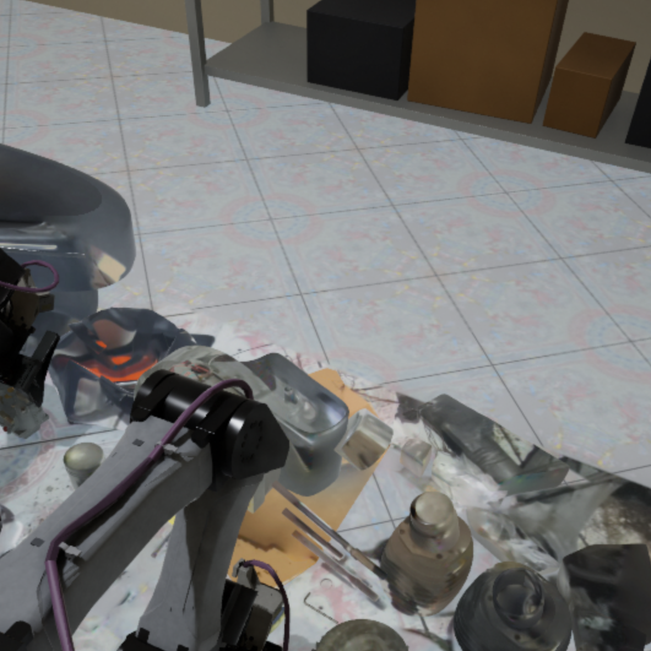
The real width of the brown ribbed metal cylinder near x=418, y=573 is roughly 12 cm.
